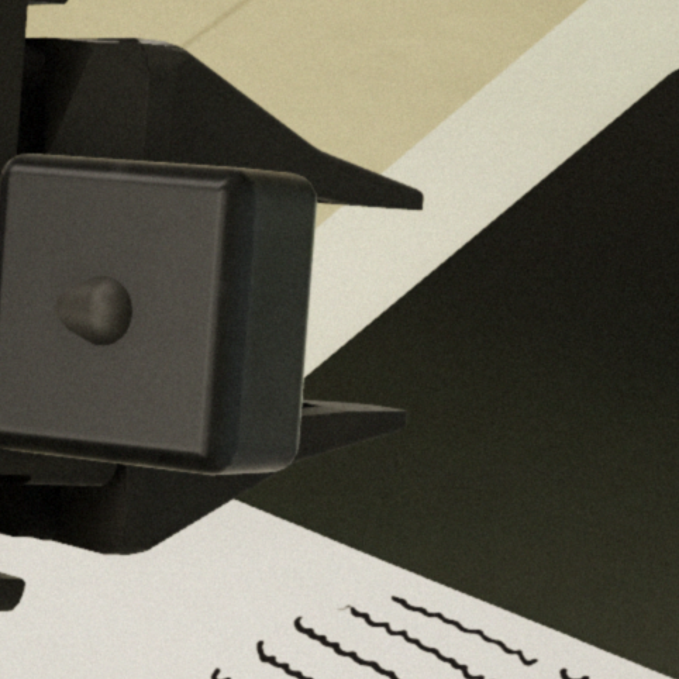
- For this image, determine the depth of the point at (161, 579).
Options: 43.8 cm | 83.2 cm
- 83.2 cm
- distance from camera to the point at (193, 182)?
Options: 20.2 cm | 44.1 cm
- 44.1 cm
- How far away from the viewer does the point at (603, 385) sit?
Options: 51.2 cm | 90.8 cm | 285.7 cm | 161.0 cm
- 90.8 cm
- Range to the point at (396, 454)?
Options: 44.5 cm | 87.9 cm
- 87.9 cm
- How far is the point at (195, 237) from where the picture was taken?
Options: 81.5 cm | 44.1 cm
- 44.1 cm
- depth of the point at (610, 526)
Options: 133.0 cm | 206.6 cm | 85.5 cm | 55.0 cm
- 85.5 cm
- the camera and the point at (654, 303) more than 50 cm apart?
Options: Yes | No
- Yes
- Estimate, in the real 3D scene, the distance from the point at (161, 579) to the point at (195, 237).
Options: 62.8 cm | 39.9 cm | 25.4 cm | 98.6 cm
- 39.9 cm
